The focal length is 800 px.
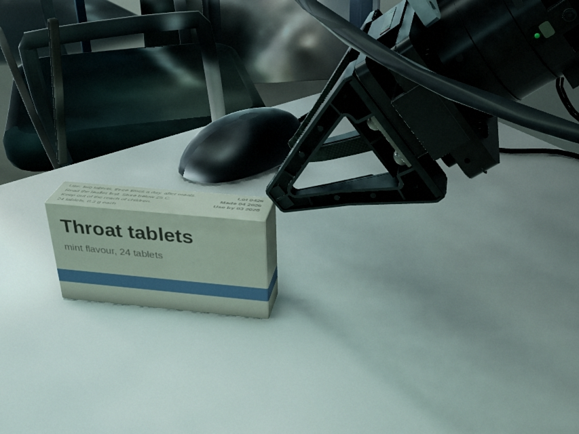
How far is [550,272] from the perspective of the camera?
46.9 centimetres

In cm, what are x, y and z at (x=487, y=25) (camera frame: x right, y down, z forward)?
(7.9, -7.7, 32.1)

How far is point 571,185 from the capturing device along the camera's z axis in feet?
1.84

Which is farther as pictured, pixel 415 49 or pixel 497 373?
pixel 497 373

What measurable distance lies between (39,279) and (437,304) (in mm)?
229

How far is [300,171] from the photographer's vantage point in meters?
0.36

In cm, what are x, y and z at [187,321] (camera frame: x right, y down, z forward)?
(-5.5, 5.6, 43.3)

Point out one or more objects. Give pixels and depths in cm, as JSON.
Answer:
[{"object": "white medicine carton", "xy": [176, 252], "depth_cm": 42.2}, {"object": "black computer mouse", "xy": [251, 139], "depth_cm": 57.4}]

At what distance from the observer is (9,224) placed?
52.7 centimetres

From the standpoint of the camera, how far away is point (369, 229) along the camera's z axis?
514 millimetres

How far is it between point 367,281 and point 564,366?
119mm

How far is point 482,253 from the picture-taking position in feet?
1.60

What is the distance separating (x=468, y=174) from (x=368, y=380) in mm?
121

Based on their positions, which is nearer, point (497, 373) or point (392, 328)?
point (497, 373)

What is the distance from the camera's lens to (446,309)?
0.44 m

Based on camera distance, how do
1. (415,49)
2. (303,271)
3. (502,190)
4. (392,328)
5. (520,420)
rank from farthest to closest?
(502,190) > (303,271) > (392,328) > (520,420) > (415,49)

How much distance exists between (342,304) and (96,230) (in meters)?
0.14

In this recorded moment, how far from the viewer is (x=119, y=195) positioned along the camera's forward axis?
428 mm
